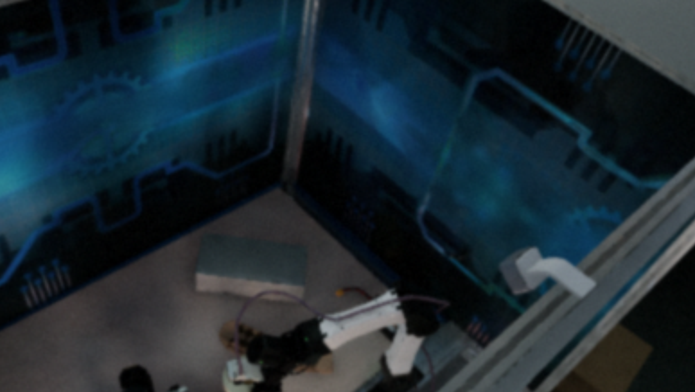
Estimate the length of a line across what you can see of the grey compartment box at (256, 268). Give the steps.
Physical size ≈ 30.4 cm
Opposite edges: (197, 261), (304, 274)
Size in the image = √((304 − 197)² + (274 − 261)²) = 108 px
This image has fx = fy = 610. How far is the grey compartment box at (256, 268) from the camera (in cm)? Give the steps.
Depth = focal length × physical size ÷ size in the image = 610 × 30.4 ÷ 108 = 171.7 cm
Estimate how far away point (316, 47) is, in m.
1.70
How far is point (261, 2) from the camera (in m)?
1.50
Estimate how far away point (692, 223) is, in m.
1.15
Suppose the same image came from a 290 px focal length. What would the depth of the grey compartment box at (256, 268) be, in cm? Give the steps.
Depth = focal length × physical size ÷ size in the image = 290 × 30.4 ÷ 108 = 81.6 cm
